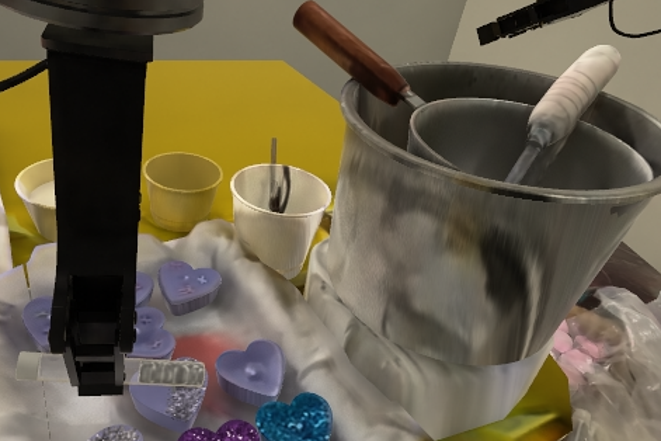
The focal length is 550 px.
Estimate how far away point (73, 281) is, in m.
0.174
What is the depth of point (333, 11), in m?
1.734
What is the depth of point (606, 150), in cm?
26.8
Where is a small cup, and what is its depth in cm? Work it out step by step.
Pixel: (185, 205)
Edges: (147, 191), (215, 191)
Span in the image = 215 - 147 = 68 px
Actual span ~ 4.7 cm
Distance from the camera = focal length * actual span / span in the image = 550 * 4.7 / 68 = 38.0 cm
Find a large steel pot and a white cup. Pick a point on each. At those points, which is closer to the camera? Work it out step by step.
Large steel pot: at (490, 257), depth ~ 22.0 cm
White cup: at (267, 222), depth ~ 33.4 cm
Depths: 22.0 < 33.4
Answer: large steel pot
